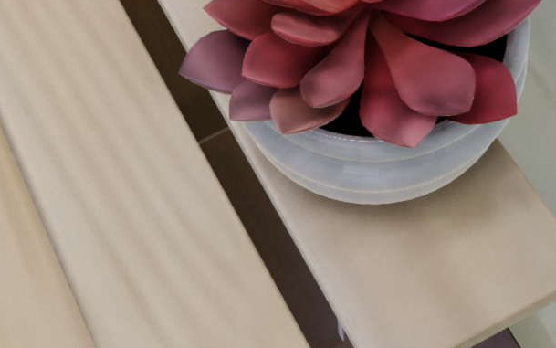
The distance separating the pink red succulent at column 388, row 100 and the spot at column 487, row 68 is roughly 1.9 centimeters.
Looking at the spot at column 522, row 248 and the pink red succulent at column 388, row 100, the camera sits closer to the pink red succulent at column 388, row 100.
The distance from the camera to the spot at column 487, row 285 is 18.3 centimeters.
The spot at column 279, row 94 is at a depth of 15.1 centimeters.
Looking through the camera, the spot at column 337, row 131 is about 16.3 centimeters away.
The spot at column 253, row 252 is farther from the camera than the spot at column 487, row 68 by 8.6 centimeters.
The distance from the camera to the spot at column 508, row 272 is 18.4 centimeters.
